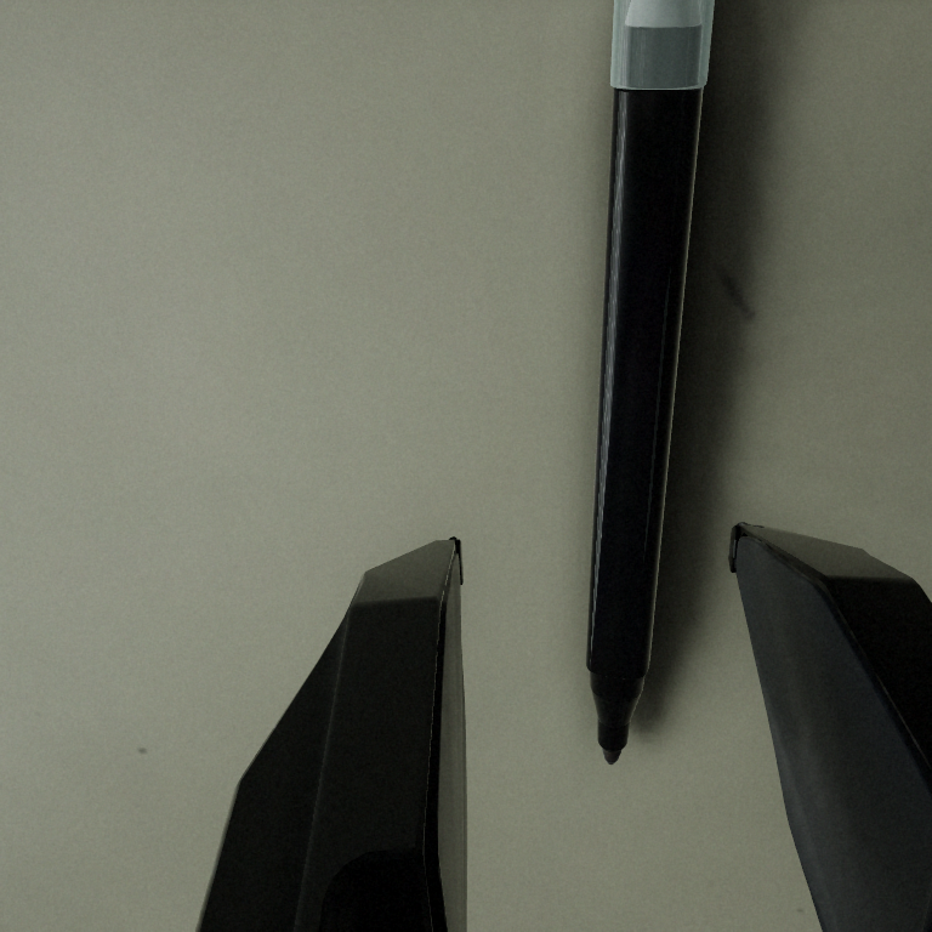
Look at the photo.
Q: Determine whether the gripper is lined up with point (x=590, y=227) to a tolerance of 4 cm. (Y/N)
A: Y.
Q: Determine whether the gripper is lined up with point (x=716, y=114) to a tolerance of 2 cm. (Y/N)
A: N.
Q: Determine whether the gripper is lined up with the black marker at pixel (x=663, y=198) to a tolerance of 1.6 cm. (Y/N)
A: N.
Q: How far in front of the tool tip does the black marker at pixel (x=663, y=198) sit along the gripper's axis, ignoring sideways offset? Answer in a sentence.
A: The forward offset of the black marker at pixel (x=663, y=198) from the gripper's fingertips along the gripper's pointing direction is 0.019 m.
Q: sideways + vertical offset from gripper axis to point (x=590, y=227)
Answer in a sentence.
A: To line the gripper up with point (x=590, y=227) in its own frame, it should move 0.002 m right and 0.029 m up.
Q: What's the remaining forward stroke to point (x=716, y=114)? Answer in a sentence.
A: Ignoring sideways offset, point (x=716, y=114) is ahead of the fingertips along the gripper's pointing direction by 0.028 m.
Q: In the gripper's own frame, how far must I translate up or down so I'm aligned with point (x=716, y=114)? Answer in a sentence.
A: The gripper's vertical error to point (x=716, y=114), expressed in its own frame, is 0.043 m up.
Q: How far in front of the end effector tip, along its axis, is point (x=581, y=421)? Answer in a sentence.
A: Projected onto the approach axis, the distance from the fingertips to point (x=581, y=421) comes to 0.031 m.
